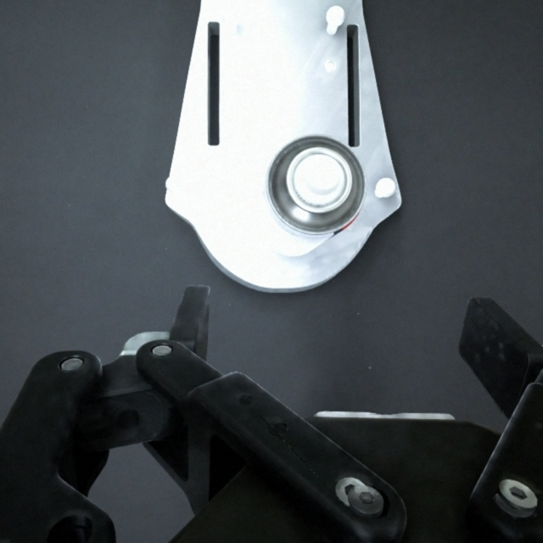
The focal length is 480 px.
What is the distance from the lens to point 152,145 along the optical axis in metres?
0.401

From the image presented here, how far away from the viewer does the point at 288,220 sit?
24.1 cm

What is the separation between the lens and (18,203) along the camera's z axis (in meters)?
0.394

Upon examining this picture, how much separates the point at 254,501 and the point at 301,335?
12.77 inches

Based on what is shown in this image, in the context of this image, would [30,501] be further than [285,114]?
No

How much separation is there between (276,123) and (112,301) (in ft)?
0.644

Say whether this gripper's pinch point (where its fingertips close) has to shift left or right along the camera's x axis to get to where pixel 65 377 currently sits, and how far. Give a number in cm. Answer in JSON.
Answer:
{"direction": "left", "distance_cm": 6.4}

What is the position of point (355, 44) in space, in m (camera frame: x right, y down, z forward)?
(0.070, -0.189, 0.402)

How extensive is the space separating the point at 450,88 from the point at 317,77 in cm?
11.9

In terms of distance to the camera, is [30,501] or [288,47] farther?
[288,47]

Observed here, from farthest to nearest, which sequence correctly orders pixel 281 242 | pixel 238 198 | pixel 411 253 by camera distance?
1. pixel 411 253
2. pixel 238 198
3. pixel 281 242

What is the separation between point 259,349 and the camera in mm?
398

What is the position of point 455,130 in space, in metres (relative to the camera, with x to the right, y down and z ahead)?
(0.157, -0.121, 0.412)

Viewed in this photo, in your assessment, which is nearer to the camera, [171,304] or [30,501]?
[30,501]

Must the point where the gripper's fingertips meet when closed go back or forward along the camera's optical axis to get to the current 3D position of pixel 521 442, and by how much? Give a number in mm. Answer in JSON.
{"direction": "back", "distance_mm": 88}

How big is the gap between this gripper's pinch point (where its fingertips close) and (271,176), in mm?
92

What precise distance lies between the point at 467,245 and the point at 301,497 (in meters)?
0.376

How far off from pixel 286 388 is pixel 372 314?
3.70 inches

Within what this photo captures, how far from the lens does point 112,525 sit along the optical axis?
7.0cm

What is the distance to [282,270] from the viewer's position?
38.1 centimetres

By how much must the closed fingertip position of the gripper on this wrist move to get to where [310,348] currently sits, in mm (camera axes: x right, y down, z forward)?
(11, 54, 227)

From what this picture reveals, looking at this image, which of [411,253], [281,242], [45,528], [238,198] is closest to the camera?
[45,528]

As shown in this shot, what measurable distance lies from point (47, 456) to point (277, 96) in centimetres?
35.2

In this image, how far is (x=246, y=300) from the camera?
0.399m

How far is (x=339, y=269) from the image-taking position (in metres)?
0.383

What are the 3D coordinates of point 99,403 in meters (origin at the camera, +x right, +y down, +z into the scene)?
(-0.038, 0.029, 0.106)

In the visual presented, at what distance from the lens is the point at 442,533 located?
73 mm
